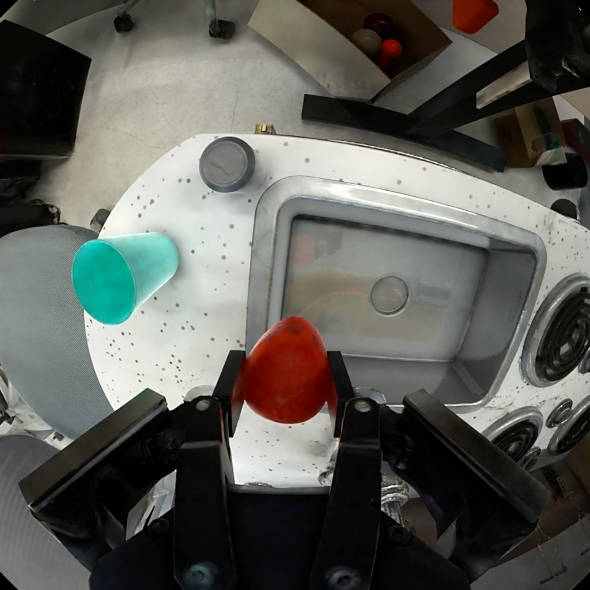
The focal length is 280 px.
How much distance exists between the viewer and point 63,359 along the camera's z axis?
33.5 cm

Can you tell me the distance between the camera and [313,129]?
0.633 metres

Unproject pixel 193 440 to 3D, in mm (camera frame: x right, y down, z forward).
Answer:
(-29, 41, 68)

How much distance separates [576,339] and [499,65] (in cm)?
35.9

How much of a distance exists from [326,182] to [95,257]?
0.151 metres

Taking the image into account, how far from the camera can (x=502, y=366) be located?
0.692 feet

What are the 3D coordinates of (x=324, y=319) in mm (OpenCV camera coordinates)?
(29, 24, 271)

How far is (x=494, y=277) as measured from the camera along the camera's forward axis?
0.232 meters

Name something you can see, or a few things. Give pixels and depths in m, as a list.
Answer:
- dark grey small cylinder (224, 176): 0.117 m
- red toy food (296, 350): 0.110 m
- teal cup (112, 263): 0.157 m

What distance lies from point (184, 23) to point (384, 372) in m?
1.014

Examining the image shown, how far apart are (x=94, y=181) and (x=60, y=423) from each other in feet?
2.316

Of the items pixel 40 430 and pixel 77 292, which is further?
pixel 40 430

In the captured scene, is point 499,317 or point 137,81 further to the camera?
point 137,81

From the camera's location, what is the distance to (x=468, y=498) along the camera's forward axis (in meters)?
0.047

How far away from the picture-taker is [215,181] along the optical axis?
11.8 cm

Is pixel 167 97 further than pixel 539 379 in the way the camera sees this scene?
Yes

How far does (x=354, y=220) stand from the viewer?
0.228 metres

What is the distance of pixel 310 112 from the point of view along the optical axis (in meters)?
0.573
